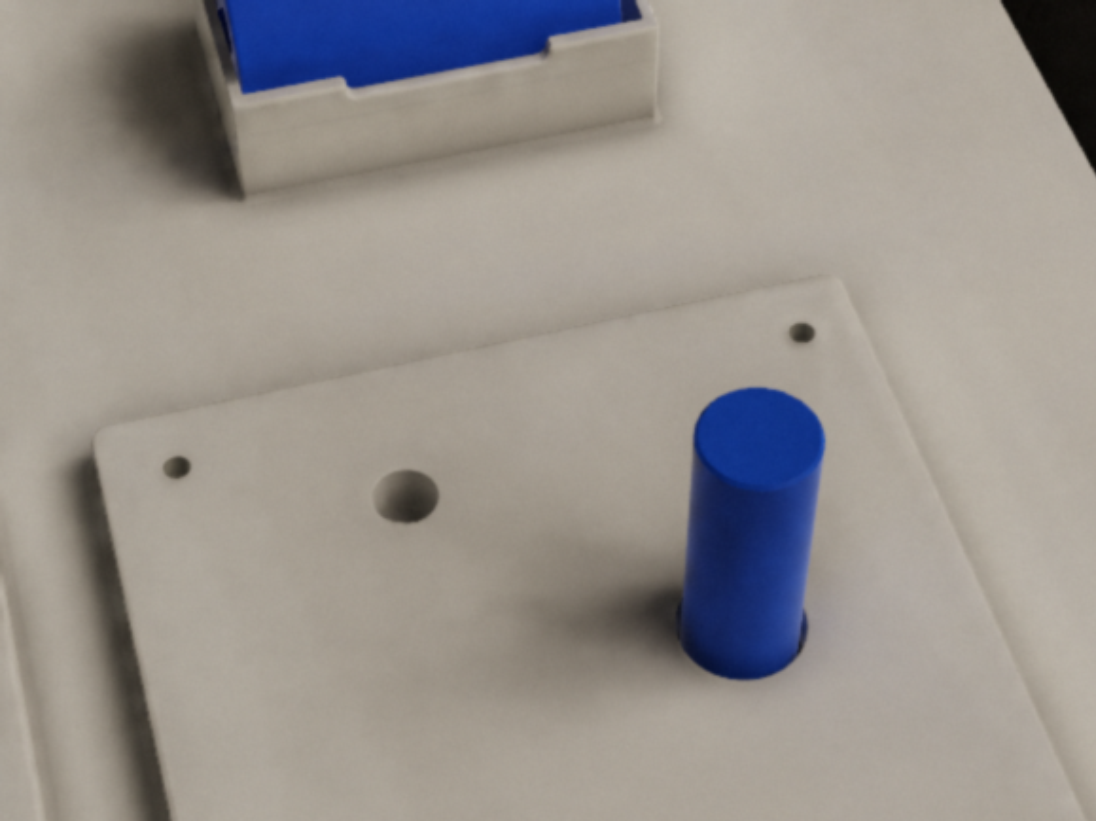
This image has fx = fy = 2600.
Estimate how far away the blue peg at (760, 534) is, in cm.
31.5
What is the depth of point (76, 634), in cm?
34.9
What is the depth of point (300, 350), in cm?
38.0
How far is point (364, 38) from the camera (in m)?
0.385
